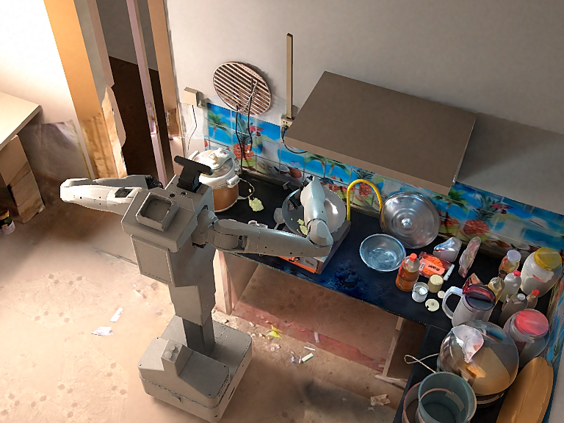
Input: Report the depth value at the steel wok lid at (x=401, y=218). Round it. Tell me briefly.
Output: The steel wok lid at (x=401, y=218) sits about 3.7 m away.
Input: what is distance of the round slatted rack at (x=256, y=106) to the camera
Round it. Tell me briefly.
Output: Roughly 3.6 m from the viewpoint.
Input: Under 3 m from the camera, the steel basin at (x=390, y=257)?
Output: no
Input: Depth to the surface at (x=425, y=392), please. Round it. Tell me briefly.
Output: It's 3.1 m away.
Input: What's the depth of the surface at (x=443, y=304) in this frame? Round it. Tell me briefly.
Output: Somewhere near 3.4 m.
Input: Assess if the surface at (x=228, y=366) is at a larger distance from the camera than the surface at (x=135, y=192).
Output: yes
Input: From the camera's viewpoint, is the surface at (x=225, y=233) closer in than the surface at (x=390, y=251)?
Output: yes
Input: Q: distance between the steel basin at (x=390, y=257) and the steel wok lid at (x=401, y=218)? Round it. Tell me briefly.
Output: Around 0.2 m.
